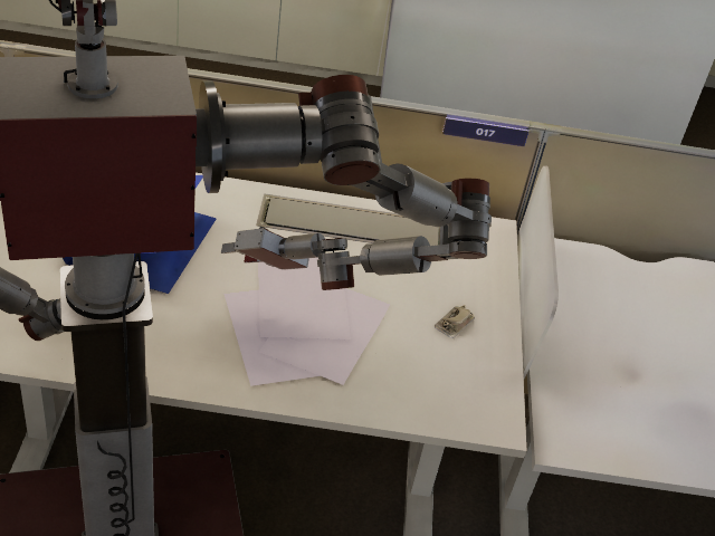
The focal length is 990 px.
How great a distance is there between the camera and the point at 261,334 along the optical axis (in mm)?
2287

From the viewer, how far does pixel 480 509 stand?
9.546ft

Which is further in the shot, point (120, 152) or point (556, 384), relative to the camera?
point (556, 384)

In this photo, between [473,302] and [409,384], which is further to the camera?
[473,302]

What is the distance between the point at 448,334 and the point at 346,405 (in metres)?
0.340

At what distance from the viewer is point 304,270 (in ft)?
8.097

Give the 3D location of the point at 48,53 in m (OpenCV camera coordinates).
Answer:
(-0.794, -0.553, 2.547)

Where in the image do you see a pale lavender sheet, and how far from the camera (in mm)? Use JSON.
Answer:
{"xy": [324, 356], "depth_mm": 2262}

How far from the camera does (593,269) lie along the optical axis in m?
2.683

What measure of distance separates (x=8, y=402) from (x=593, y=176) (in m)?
1.835

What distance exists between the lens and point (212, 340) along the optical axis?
2.264 m

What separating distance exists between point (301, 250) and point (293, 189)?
0.637 metres

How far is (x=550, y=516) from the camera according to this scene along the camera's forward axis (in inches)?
115.07

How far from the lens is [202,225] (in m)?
2.554

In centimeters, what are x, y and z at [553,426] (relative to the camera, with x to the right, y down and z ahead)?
(44.5, 35.9, 225.1)

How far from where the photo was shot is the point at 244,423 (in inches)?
119.51

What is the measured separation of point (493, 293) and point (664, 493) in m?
1.020

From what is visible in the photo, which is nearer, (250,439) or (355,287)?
(355,287)
